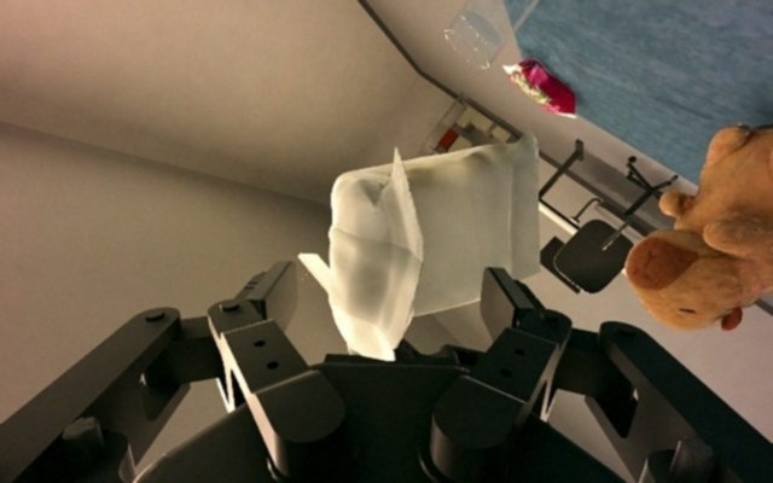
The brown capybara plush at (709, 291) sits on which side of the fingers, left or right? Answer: right
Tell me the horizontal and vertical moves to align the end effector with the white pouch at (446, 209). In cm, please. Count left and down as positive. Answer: -3.3, -1.6
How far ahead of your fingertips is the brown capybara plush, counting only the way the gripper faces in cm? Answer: 17.4
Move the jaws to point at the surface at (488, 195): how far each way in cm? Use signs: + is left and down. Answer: -5.7, -2.4
